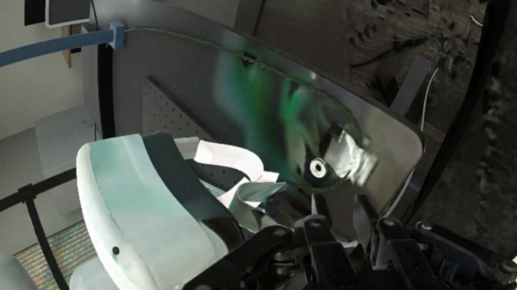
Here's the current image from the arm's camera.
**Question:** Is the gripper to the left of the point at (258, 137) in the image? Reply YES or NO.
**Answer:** NO

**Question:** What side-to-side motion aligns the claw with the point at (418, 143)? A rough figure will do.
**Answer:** 8 cm to the right

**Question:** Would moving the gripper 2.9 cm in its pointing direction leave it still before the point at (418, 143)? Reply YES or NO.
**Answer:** YES

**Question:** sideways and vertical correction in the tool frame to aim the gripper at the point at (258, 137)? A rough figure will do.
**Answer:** 8 cm to the left / 2 cm up

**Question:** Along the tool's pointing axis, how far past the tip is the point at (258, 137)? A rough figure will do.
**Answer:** ~17 cm

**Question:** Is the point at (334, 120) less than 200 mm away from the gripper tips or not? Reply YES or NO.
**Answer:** YES

